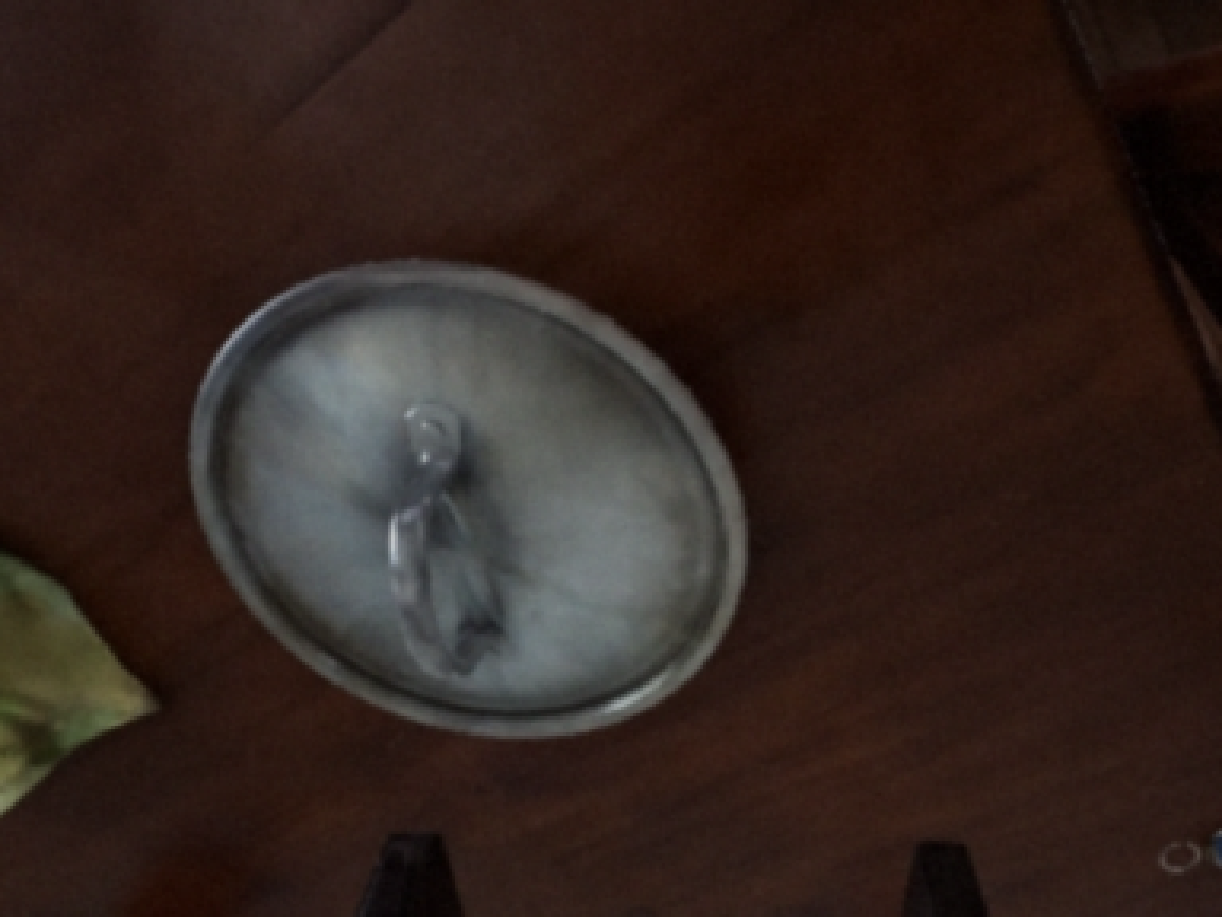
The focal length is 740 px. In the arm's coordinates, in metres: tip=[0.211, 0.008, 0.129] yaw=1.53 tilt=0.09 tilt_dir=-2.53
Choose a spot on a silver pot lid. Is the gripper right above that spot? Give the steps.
Silver pot lid: pixel (501, 546)
Going straight down, the gripper lands at: (721, 446)
Error right in the picture ≈ -0.075 m
Error up in the picture ≈ -0.037 m
Picture right, in the arm's axes = (cos(yaw), sin(yaw)) = (cos(1.53), sin(1.53)) = (0.041, 0.999)
Picture up, in the arm's axes = (-sin(yaw), cos(yaw)) = (-0.999, 0.041)
Move = error right · picture right + error up · picture up = -0.075 · (0.041, 0.999) + (-0.037) · (-0.999, 0.041) = (0.034, -0.076) m
New position = tip + move = (0.211, 0.008) + (0.034, -0.076) = (0.245, -0.068) m
Length of the move = √(0.034² + (-0.076)²) = 0.083 m
Lined up (within 0.02 m)? 0.083 ≥ 0.02, so no
